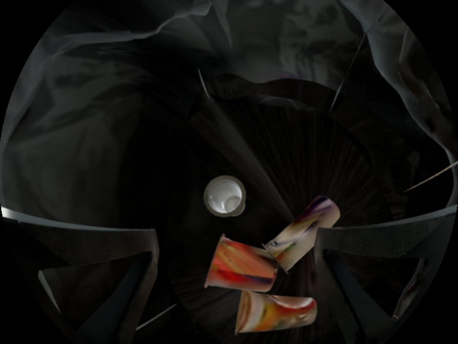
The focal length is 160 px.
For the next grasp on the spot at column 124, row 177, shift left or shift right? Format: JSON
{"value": "left"}

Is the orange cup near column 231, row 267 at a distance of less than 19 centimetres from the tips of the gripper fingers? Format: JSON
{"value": true}

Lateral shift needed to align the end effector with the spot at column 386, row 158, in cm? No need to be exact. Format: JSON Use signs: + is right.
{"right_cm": 24}

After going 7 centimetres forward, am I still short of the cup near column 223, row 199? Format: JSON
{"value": true}

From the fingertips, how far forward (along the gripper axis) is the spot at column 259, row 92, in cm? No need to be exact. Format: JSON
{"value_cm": 20}

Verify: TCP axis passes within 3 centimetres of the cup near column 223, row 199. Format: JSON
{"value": true}

